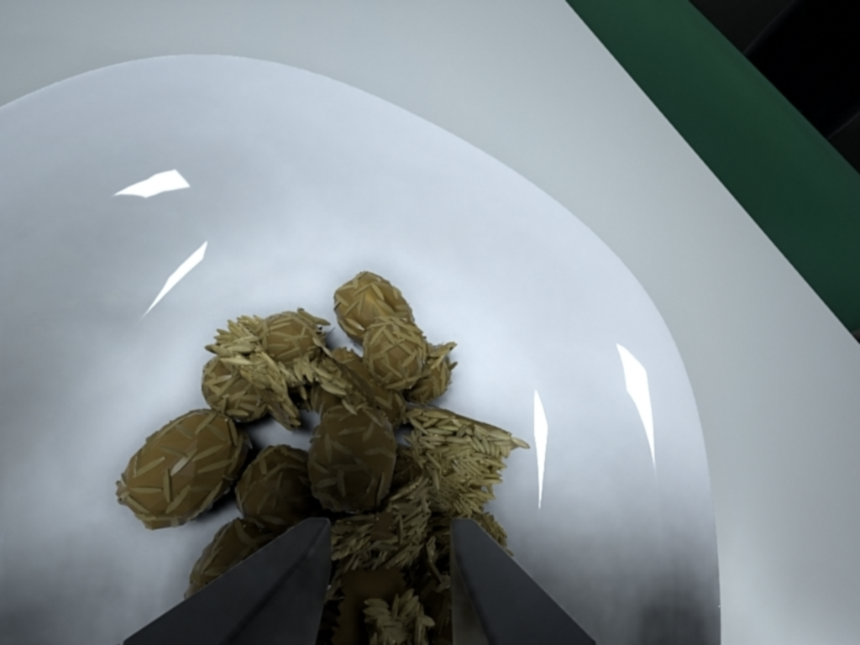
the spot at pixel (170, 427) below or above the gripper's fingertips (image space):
Above
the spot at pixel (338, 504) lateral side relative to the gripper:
Left
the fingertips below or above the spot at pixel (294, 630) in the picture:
Above
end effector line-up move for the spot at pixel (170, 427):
5 centimeters left, 2 centimeters up
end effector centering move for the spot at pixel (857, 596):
22 centimeters right, 11 centimeters down
